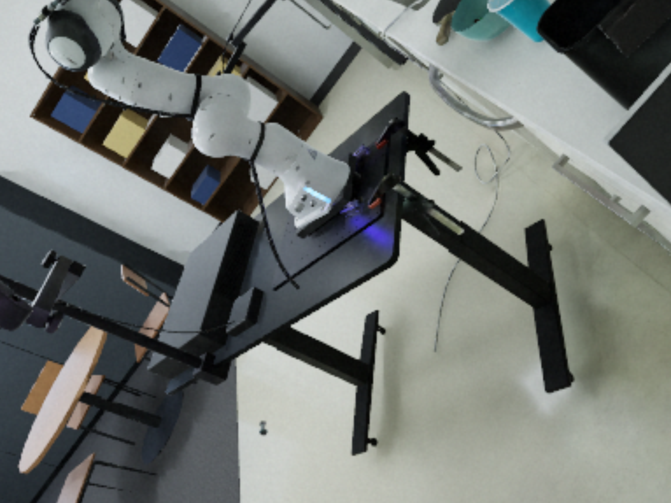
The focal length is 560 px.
Input: So how far away from us is the spot at pixel <426, 262> in this picture in meters? Digits only.
Output: 2.52
Input: Farther one, the spot at pixel <424, 481> or the spot at pixel <233, 323>?
Output: spot at pixel <424, 481>
Input: depth from camera for the spot at pixel <279, 293>
Measure in meters. Digits only.
Output: 1.56
Input: From this vantage point, how far off is the spot at pixel <522, 344> in meters? Digits only.
Output: 1.85
Input: How far does the camera sit from the spot at pixel <484, 151> in meters? Digits only.
Output: 2.56
Input: Between the spot at pixel <233, 323> and the spot at pixel <522, 344>, how far is it in meters? Digits only.
Output: 0.95
